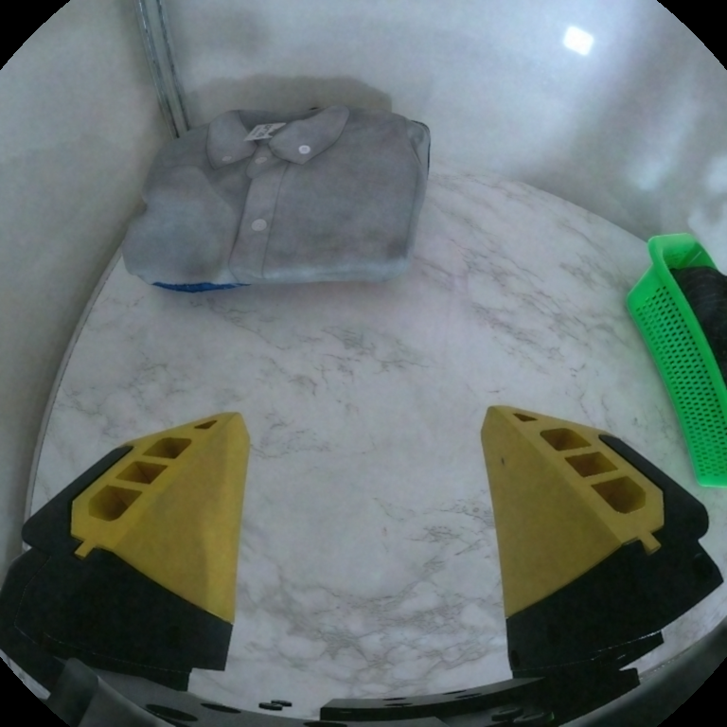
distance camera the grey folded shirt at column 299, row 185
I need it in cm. 21.1 centimeters
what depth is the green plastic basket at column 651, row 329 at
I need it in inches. 11.8 inches
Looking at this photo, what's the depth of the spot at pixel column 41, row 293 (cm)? 23.8 centimeters
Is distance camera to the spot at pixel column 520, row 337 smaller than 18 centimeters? No
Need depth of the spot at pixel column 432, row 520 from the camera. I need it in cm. 23.3 centimeters
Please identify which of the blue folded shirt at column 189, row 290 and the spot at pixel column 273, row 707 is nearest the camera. The spot at pixel column 273, row 707
